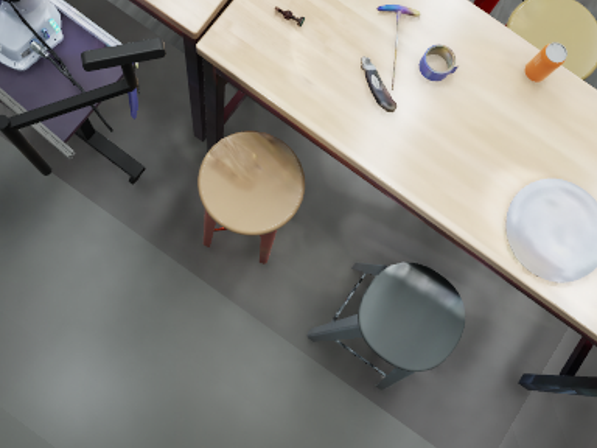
The segment joining the blue tape roll seen at [425, 72] and the spot at pixel [311, 290] has a length of 1.14 m.
The segment joining the orange can seen at [548, 64] and the stool seen at [260, 187] has a length of 0.88 m.
The segment joining the spot at pixel [118, 282] and the utility knife seen at [381, 95] has a length of 1.36 m.
The segment joining the white plate seen at [557, 226] and the blue handled hex key seen at [389, 8] has a length of 0.76 m.
The segment joining the spot at pixel [391, 192] and the spot at pixel [408, 255] has a length of 1.01 m.
The segment joining the spot at pixel [48, 409] and the spot at pixel [345, 381] has a length of 1.15 m.
In terms of distance to the camera, between the white plate seen at [557, 226] and the spot at pixel [118, 282] the larger belongs to the spot at pixel [118, 282].
The camera's distance to the blue handled hex key seen at [389, 8] comes out to 1.89 m.
